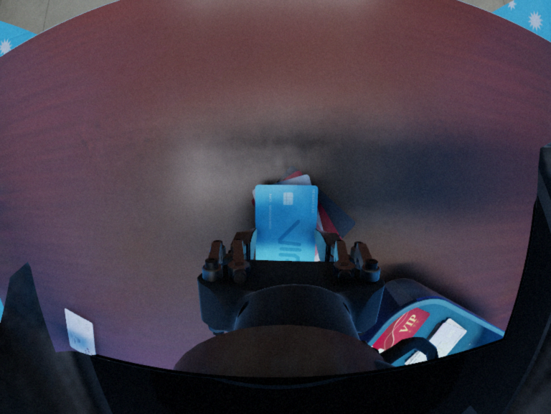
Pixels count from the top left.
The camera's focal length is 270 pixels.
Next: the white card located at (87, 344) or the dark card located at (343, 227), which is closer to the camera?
The dark card.
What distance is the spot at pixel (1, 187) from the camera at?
25.8 cm.
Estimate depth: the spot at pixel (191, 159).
25.0 cm.
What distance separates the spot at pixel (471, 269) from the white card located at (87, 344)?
54.9 cm.
